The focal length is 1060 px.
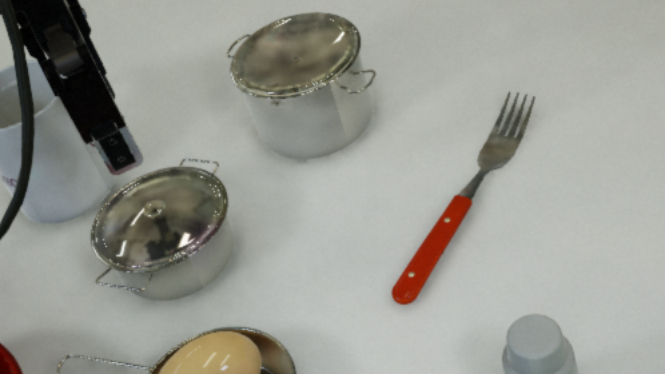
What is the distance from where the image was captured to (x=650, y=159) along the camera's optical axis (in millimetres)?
708

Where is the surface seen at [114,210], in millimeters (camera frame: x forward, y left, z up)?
(739, 152, -16)

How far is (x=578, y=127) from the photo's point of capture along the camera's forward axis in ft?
2.448

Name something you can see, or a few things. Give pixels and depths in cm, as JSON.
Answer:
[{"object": "silver pot", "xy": [176, 285], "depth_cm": 71.0}, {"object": "fork", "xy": [407, 289], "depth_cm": 66.8}, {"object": "silver lid", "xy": [159, 207], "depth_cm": 71.5}, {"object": "brown egg", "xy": [200, 363], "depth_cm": 61.8}]

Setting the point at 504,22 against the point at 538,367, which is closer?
the point at 538,367

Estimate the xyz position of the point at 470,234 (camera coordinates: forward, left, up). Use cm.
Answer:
(70.0, -9.2, -3.1)

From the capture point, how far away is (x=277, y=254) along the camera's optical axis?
73.0 cm

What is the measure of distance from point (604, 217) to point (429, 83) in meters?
0.198

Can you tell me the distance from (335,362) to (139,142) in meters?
0.296

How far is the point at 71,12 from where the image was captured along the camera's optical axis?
23.46 inches

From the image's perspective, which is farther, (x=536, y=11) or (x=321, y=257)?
(x=536, y=11)

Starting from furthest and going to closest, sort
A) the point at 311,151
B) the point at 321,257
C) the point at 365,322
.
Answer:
the point at 311,151, the point at 321,257, the point at 365,322

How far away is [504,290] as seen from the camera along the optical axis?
660 mm

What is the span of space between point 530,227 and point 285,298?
0.168m

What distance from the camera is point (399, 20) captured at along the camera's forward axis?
0.888 meters

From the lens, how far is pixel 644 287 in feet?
2.084

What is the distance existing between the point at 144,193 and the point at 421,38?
0.271 m

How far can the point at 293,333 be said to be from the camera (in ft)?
2.222
